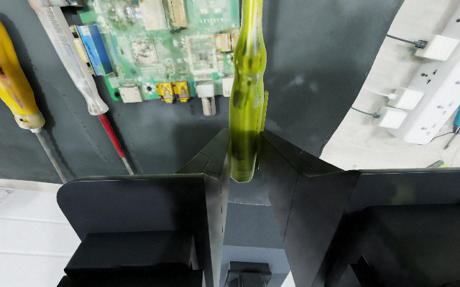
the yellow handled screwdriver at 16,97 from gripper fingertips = 161 mm.
